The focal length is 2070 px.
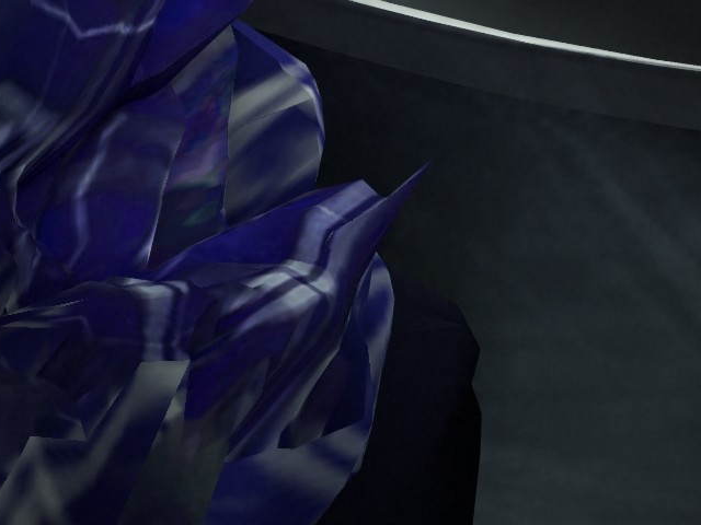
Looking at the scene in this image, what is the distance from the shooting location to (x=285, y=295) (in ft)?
0.986

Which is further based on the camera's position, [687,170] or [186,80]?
[687,170]

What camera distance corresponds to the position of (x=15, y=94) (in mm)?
287

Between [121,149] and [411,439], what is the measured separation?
8.1 centimetres

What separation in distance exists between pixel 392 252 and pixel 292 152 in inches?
4.45

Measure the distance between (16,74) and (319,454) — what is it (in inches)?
2.78

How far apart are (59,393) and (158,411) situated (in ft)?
0.046

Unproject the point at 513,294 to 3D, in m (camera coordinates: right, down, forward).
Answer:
(0.034, 0.007, 0.438)

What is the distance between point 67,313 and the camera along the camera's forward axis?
27.3cm

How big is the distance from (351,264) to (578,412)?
0.493 ft

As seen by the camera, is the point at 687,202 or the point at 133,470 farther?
the point at 687,202

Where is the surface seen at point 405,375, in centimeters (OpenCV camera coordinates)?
(1.0, 2.0, 36.7)

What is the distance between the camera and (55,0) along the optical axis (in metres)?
0.295

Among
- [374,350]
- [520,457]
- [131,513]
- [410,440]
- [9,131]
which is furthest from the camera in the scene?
[520,457]

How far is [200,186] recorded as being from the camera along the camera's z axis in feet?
1.097

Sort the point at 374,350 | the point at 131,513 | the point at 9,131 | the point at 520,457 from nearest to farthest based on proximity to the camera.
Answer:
the point at 131,513 → the point at 9,131 → the point at 374,350 → the point at 520,457

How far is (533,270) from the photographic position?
429 mm

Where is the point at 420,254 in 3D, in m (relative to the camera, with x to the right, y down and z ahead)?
(0.015, -0.002, 0.446)

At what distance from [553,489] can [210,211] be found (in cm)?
16.6

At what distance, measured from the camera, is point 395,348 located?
1.201 feet

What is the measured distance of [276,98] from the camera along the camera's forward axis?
345 millimetres

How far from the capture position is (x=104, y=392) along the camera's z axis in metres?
0.264

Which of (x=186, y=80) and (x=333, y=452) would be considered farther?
(x=186, y=80)
